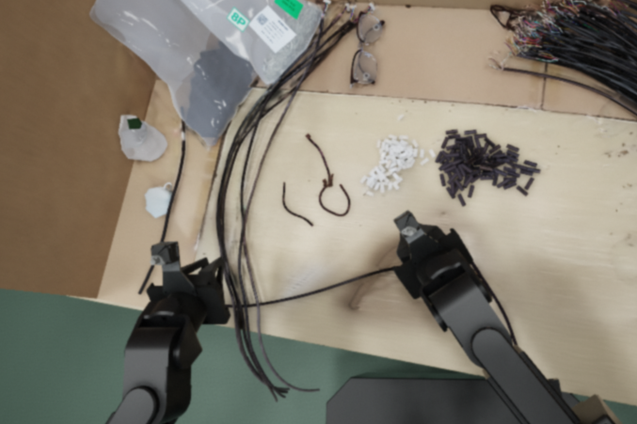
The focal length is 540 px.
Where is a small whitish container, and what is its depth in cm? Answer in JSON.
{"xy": [142, 142], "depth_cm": 96.9}
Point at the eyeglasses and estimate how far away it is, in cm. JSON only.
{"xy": [368, 26], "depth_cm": 95.6}
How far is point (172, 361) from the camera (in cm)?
64.1
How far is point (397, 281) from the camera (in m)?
0.870
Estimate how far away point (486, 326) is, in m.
0.654
